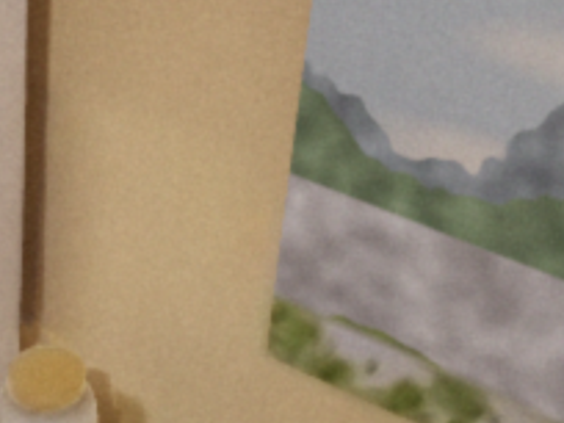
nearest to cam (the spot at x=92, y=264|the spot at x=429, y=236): spot at x=429, y=236
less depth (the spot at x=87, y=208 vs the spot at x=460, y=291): spot at x=460, y=291
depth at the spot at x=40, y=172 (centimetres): 57
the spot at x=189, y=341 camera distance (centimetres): 56
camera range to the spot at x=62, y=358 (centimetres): 50
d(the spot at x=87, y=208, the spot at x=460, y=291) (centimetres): 21
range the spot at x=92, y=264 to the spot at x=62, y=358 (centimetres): 9
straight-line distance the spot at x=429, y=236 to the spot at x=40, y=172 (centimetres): 22
